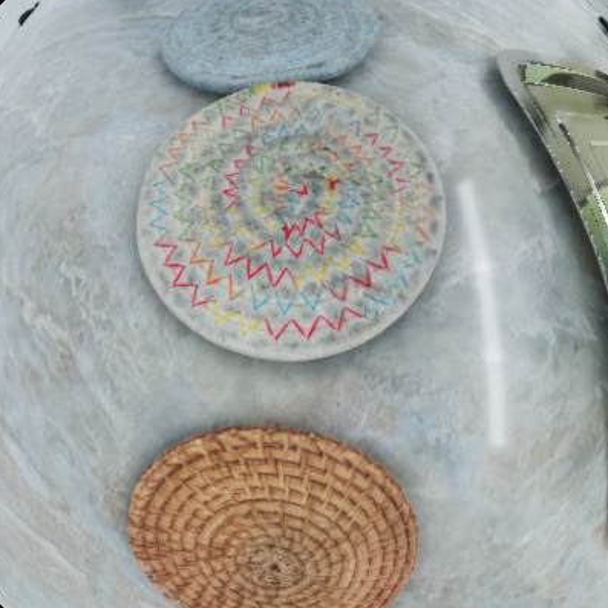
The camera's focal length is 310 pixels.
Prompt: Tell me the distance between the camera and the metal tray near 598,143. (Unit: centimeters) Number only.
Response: 11.6

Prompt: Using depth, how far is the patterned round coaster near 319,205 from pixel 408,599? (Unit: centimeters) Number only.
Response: 16.5

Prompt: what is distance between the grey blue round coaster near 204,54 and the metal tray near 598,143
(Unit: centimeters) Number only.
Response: 23.5

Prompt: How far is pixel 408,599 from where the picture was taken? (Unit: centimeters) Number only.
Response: 8.6

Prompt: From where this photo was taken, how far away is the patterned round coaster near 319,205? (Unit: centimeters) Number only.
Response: 9.5

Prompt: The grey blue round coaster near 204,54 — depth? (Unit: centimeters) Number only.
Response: 10.1

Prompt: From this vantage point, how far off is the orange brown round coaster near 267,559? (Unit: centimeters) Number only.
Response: 8.3

